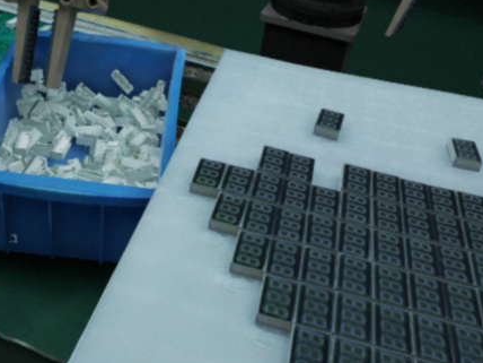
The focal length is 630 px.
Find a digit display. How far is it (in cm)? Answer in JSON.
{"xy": [322, 233], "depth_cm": 29.7}
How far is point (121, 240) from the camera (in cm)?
37.0
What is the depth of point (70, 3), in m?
0.434
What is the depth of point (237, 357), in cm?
23.8
